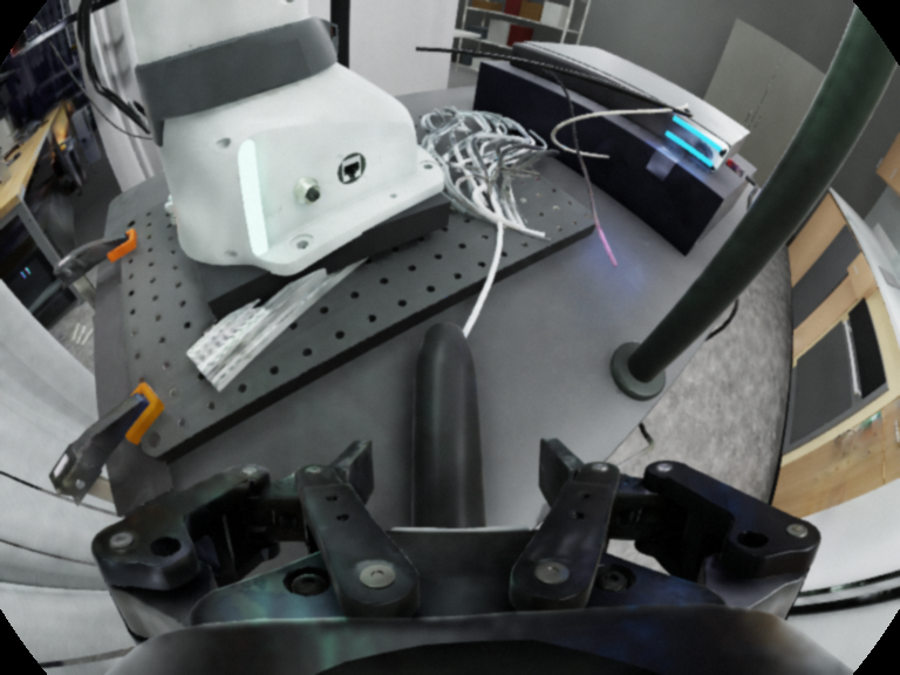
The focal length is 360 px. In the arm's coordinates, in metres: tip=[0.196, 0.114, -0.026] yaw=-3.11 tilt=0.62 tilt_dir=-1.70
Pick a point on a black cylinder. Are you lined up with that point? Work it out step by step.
Black cylinder: pixel (443, 471)
Where the gripper would land if lowered straight down: (446, 478)
Error right in the picture ≈ -0.002 m
Error up in the picture ≈ 0.003 m
Picture right, in the arm's axes = (cos(yaw), sin(yaw)) = (cos(-3.11), sin(-3.11)) = (-1.000, -0.032)
Picture up, in the arm's axes = (-sin(yaw), cos(yaw)) = (0.032, -1.000)
Move = error right × picture right + error up × picture up = -0.002 × (-1.000, -0.032) + 0.003 × (0.032, -1.000) = (0.002, -0.003) m
Goal = tip + move = (0.196, 0.114) + (0.002, -0.003) = (0.198, 0.111) m
Length of the move = √(0.002² + (-0.003)²) = 0.004 m
Lined up (within 0.02 m)? 0.004 < 0.02, so yes
